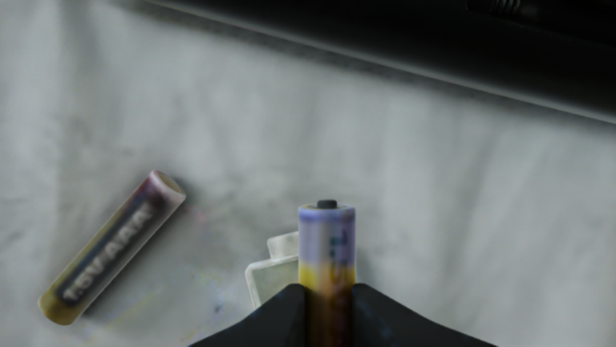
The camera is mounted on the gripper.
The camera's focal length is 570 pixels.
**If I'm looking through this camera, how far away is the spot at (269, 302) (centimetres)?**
8.4 centimetres.

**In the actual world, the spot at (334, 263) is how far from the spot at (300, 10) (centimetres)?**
5.4 centimetres.

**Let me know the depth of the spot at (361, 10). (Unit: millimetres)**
116 millimetres.

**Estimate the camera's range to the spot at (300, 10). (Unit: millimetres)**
119 millimetres.

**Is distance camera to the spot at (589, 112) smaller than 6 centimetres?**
No.

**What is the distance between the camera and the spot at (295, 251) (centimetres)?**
13.9 centimetres.

